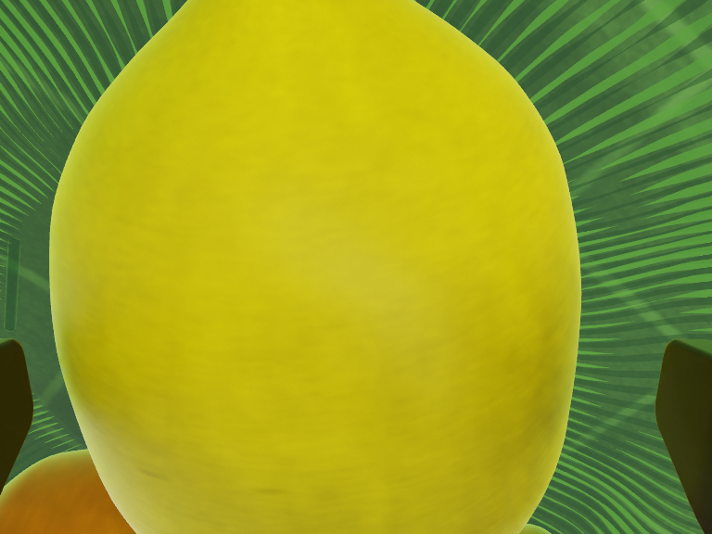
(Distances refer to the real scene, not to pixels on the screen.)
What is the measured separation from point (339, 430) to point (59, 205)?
39mm

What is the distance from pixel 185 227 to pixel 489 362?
0.031 meters

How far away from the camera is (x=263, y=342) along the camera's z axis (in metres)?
0.073

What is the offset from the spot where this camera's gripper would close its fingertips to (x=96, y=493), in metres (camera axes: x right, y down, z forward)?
(-0.046, 0.030, 0.057)

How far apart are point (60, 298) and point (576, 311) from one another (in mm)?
56

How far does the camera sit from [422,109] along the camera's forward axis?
0.078 m

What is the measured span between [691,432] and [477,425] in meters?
0.023

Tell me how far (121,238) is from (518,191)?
0.126 ft

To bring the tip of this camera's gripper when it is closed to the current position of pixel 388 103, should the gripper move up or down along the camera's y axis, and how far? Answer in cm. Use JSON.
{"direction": "up", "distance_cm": 2.7}

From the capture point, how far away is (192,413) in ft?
0.254

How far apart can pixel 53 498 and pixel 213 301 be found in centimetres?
9.6

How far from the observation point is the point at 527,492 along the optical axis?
92 mm

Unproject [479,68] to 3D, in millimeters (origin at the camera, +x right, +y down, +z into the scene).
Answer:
(13, -21, 87)

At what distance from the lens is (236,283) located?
0.239 ft

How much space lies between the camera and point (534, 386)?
0.085m

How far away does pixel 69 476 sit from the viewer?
0.155m

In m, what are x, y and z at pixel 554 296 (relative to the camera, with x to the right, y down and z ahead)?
(0.021, 0.003, 0.086)

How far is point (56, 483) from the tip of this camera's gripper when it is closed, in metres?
0.086

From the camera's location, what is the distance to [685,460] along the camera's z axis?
0.086m

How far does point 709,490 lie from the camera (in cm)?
8.1

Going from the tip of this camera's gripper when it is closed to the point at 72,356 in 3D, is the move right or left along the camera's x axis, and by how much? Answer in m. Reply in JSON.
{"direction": "left", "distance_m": 0.029}

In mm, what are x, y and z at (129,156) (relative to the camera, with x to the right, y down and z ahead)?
(-21, -10, 79)
